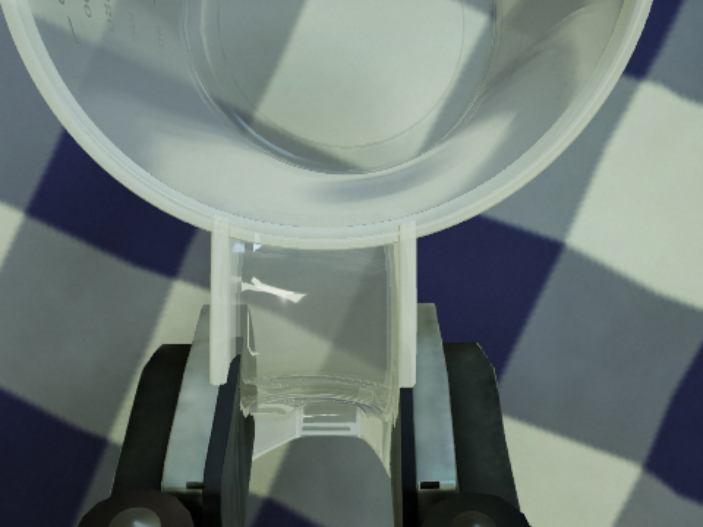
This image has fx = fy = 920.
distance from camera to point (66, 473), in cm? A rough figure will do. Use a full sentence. Point (66, 473) is at a depth of 23 cm.
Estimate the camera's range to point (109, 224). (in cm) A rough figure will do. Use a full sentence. The camera sees point (109, 224) at a depth of 22 cm.
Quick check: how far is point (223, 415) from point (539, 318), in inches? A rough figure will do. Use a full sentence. The straight-line distance between point (223, 415) and point (539, 318) is 5 in.
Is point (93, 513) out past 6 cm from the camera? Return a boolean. true
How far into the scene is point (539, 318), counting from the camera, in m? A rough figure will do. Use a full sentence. Relative to the camera, point (539, 318) sits at a depth of 0.23 m.
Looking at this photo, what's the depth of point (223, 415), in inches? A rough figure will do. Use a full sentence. Point (223, 415) is at a depth of 5 in.
